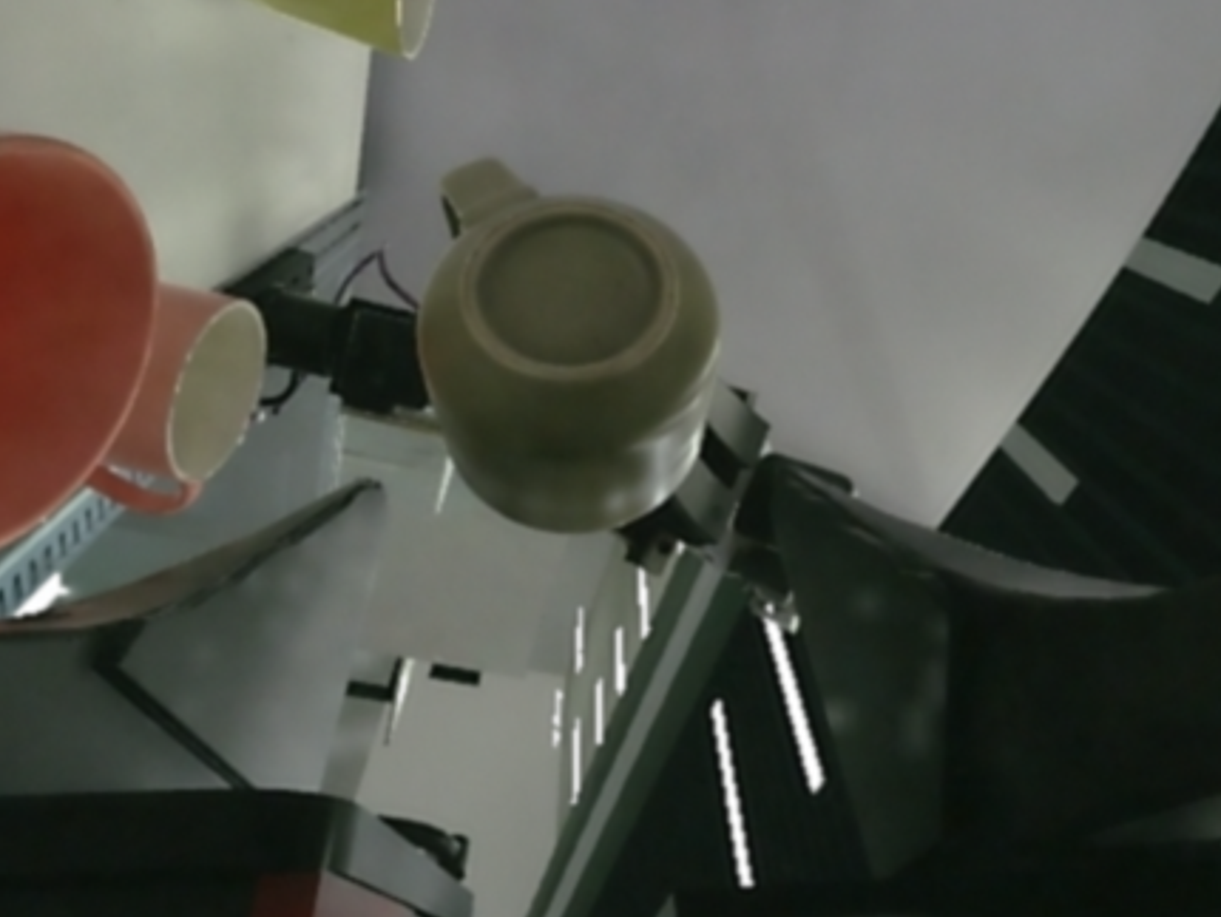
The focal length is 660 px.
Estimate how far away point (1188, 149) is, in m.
0.800
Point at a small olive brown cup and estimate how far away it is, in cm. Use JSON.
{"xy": [557, 441], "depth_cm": 11.6}
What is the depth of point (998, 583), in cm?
7.9
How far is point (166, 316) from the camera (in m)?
0.259
